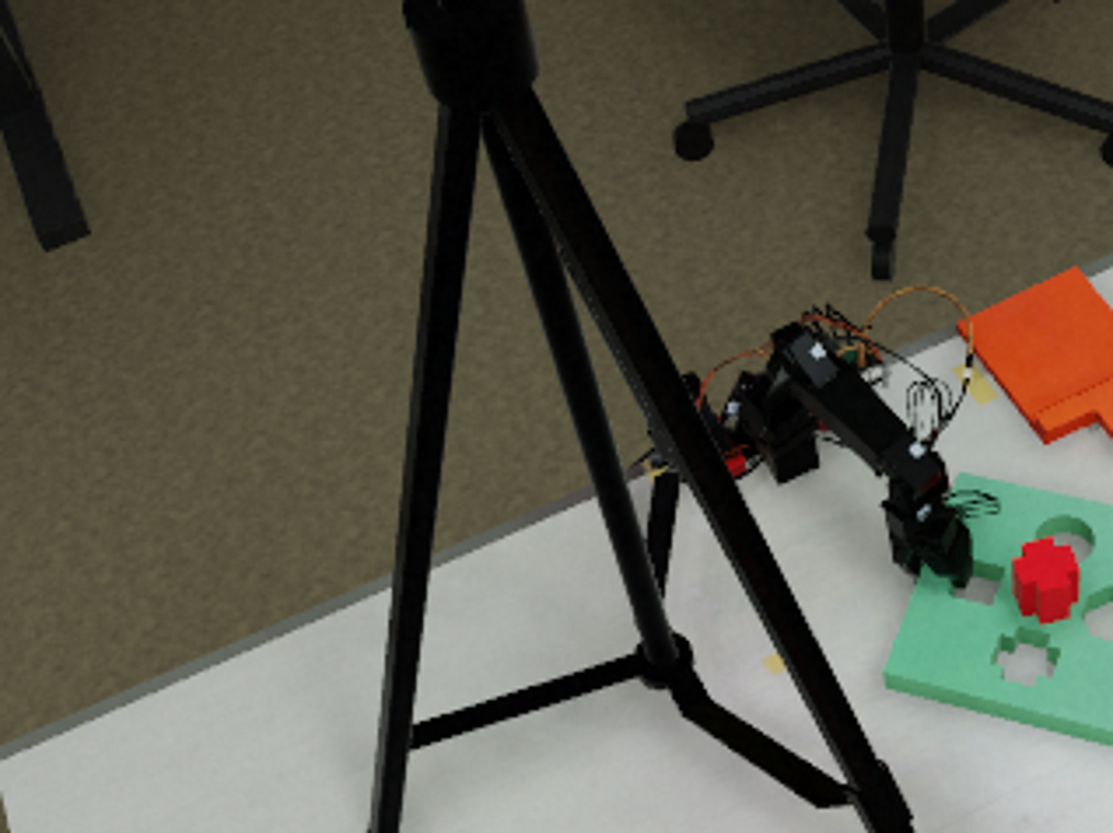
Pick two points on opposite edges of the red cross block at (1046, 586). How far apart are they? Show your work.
True size ≈ 5.8 cm
Opposite edges: (1046, 535), (1046, 623)
Size in the image = 623 - 535 = 88 px
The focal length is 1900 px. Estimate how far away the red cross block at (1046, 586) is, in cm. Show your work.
Distance from the camera = focal length * true size / size in the image = 1900 * 5.8 / 88 = 125.2 cm
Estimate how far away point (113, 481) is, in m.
2.456
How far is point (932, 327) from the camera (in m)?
2.426
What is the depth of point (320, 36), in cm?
295.7
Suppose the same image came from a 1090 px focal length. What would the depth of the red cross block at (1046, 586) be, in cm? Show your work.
Distance from the camera = focal length * true size / size in the image = 1090 * 5.8 / 88 = 71.8 cm
